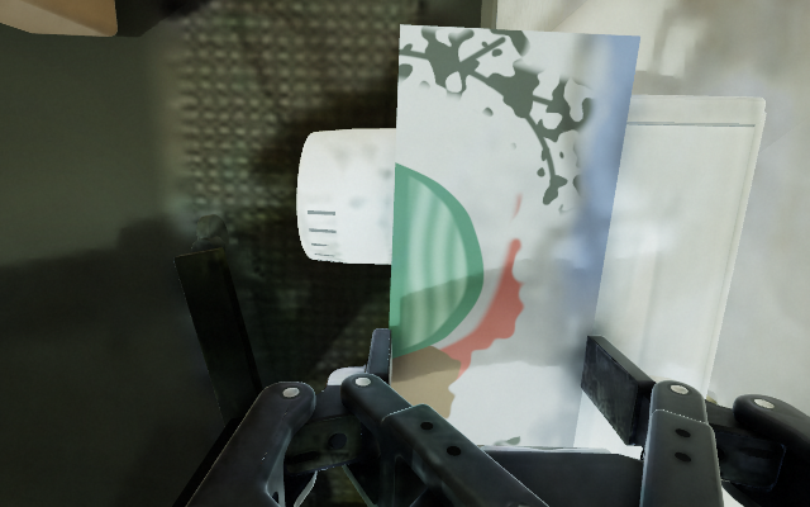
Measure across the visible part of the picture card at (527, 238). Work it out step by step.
Actual size ≈ 7.7 cm
Endpoints: (392, 232), (607, 242)
Size in pixels = sqrt((607 - 392)^2 + (242 - 232)^2) = 215 px
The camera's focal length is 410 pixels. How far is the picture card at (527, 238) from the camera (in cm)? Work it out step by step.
Depth = focal length * actual size / size in pixels = 410 * 7.7 / 215 = 14.7 cm
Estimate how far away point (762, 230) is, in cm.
14.9
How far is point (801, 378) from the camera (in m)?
0.13
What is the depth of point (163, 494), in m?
0.91
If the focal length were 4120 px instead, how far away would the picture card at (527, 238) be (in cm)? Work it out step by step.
Depth = focal length * actual size / size in pixels = 4120 * 7.7 / 215 = 147.6 cm
